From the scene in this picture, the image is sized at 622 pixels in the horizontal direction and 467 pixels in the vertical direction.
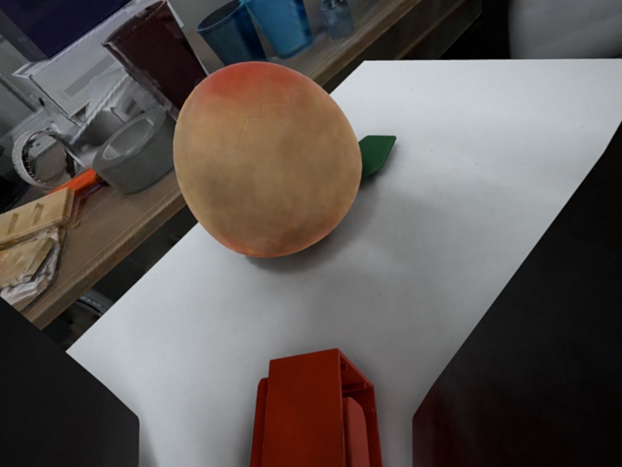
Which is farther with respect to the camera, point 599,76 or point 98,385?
point 599,76

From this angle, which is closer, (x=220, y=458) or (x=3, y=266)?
(x=220, y=458)

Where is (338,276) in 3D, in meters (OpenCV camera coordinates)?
(0.011, 0.017, 0.141)

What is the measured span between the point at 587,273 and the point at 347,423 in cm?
7.0

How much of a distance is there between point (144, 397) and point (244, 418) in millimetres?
51

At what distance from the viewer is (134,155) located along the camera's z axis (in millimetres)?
407

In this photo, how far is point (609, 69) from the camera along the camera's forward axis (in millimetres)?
148

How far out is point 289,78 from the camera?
4.65 inches

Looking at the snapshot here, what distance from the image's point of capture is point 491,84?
0.567 ft

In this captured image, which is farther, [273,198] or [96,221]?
[96,221]

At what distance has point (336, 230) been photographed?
0.157m

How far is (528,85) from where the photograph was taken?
16.2cm

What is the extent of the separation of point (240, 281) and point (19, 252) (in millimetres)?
400

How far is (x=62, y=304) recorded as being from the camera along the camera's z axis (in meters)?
0.388

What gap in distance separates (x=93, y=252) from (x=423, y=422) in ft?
1.371

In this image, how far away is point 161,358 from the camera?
15.4cm

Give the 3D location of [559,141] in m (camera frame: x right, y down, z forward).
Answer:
(0.096, -0.035, 0.136)
